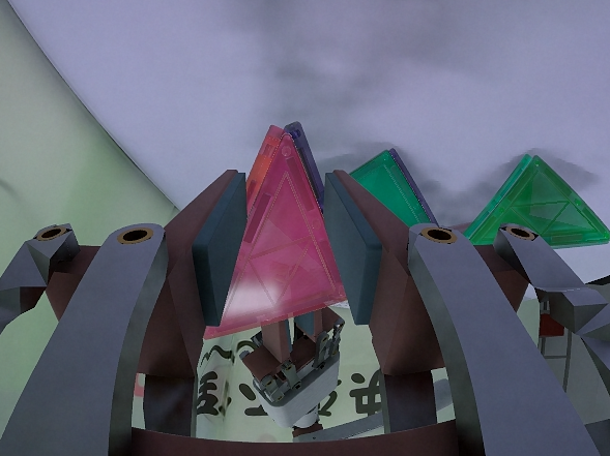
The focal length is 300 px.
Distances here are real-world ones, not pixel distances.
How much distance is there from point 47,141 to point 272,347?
21.4 cm

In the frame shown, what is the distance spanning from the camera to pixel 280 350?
18.9 cm

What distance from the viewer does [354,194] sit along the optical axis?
79 millimetres

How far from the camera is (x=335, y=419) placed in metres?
0.54

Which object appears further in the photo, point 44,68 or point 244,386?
point 244,386

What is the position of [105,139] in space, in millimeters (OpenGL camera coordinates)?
(-164, 72, -201)

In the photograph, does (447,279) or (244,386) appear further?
(244,386)

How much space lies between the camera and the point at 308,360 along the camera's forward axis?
23.5 centimetres

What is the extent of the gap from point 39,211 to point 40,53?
10.7cm

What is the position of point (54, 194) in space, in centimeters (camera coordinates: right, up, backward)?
(-18.0, 2.3, -16.3)

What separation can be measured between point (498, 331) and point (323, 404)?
25.64 inches

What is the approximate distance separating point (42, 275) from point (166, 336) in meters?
0.02

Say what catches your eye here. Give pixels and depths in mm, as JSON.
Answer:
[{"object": "green tile", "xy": [477, 219], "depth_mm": 161}]

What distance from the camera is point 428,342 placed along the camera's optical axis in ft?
0.15

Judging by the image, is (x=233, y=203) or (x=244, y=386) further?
(x=244, y=386)

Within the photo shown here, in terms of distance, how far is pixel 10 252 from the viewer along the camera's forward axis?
0.423 feet

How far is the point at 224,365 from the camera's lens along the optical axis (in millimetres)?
598

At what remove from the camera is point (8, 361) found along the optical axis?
124 millimetres
